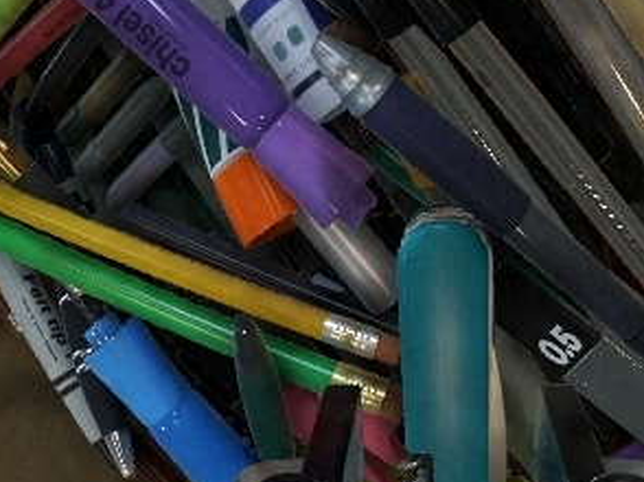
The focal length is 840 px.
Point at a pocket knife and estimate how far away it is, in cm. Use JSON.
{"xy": [458, 283], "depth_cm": 16.6}
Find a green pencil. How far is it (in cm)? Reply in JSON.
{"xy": [174, 312], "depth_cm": 19.5}
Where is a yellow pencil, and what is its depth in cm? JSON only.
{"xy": [272, 307], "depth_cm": 19.7}
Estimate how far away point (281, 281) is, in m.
0.208
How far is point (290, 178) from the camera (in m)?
0.174
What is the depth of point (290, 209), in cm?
18.7
